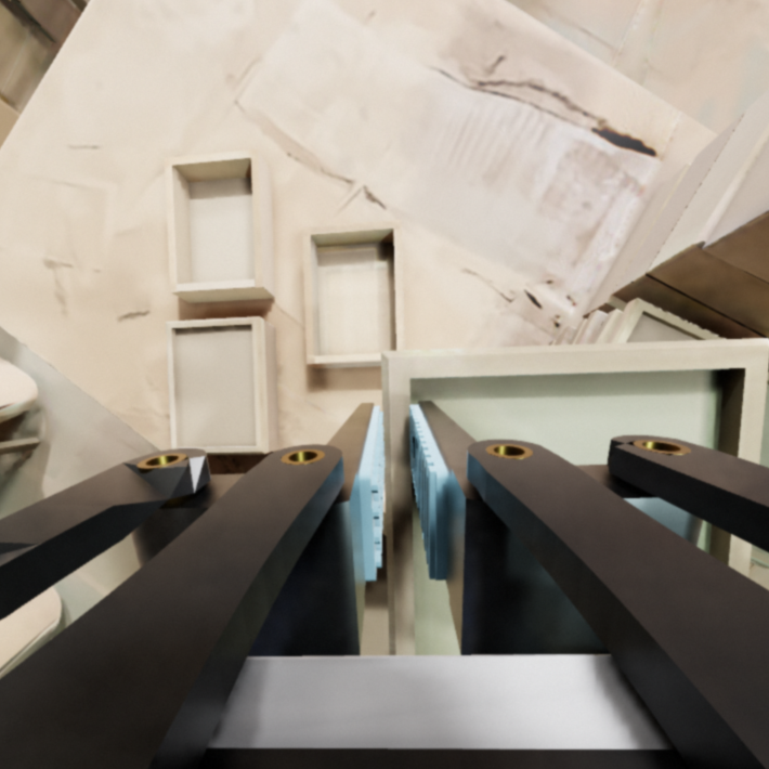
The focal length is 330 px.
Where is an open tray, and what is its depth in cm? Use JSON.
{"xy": [235, 219], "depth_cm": 46.8}
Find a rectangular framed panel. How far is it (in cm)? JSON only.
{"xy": [204, 360], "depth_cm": 43.6}
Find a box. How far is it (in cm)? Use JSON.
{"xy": [759, 227], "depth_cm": 22.9}
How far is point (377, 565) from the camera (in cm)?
6.2
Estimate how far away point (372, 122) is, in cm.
45.5
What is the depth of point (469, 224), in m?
0.45
